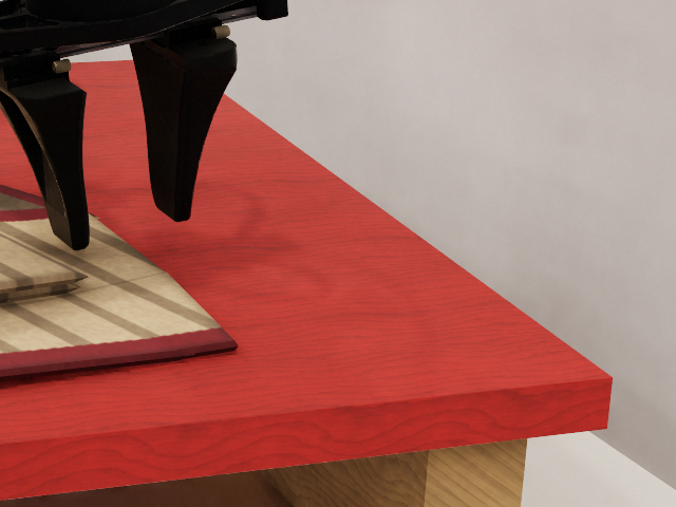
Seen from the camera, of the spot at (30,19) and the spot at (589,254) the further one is the spot at (589,254).
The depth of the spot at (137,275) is 0.94 meters.
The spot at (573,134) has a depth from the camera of 1.12 meters.
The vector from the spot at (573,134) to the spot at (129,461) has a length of 0.37 meters.
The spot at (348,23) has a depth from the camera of 1.29 meters.
